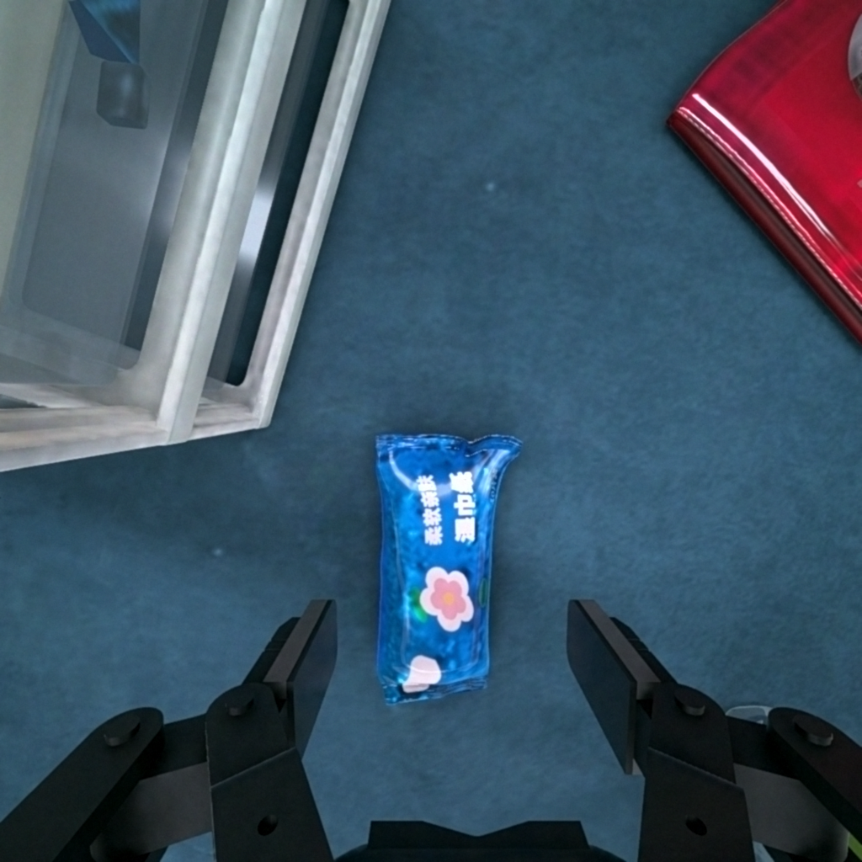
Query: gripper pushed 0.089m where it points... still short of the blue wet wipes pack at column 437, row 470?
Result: No.
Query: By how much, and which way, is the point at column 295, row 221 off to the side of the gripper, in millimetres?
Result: Left by 67mm.
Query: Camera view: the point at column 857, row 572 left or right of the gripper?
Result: Right.
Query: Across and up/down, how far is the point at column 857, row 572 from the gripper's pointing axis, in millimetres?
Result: Right by 209mm, down by 17mm.
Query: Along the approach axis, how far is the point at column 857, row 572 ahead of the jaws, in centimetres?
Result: Approximately 7.2cm.
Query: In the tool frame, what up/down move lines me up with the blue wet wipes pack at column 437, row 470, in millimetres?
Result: Up by 41mm.
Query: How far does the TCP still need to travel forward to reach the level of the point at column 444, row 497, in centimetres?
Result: Approximately 4.2cm.
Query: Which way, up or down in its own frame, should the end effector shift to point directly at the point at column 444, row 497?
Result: Up.
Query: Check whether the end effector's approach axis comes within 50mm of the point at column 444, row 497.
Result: Yes.
